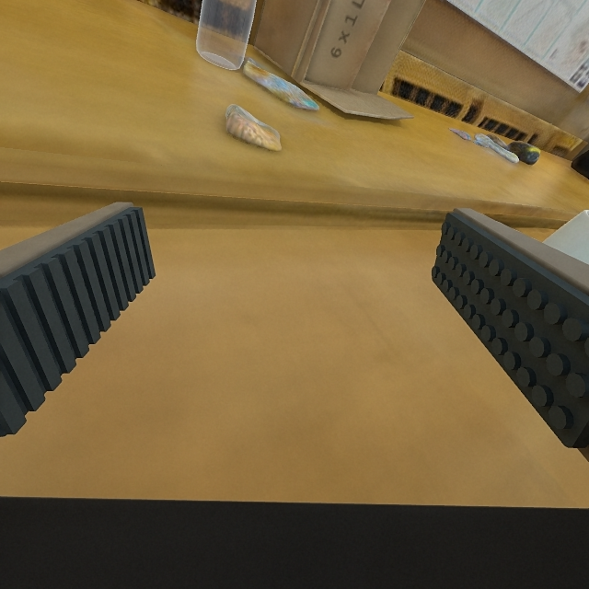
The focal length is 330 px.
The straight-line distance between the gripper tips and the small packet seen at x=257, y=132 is 0.247 meters.
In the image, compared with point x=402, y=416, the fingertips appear higher.
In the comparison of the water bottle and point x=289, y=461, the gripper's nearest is point x=289, y=461.
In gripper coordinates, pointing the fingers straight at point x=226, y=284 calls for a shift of 0.053 meters to the left and 0.086 meters down.
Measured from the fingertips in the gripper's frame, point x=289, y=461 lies 0.003 meters to the left, 0.139 meters down and 0.021 meters forward.
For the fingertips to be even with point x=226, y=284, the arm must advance 0.132 meters.
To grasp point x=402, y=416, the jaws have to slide right.
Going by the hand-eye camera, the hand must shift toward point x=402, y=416 down.
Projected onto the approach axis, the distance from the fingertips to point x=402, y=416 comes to 0.070 meters.
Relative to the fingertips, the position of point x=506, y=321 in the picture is lower.
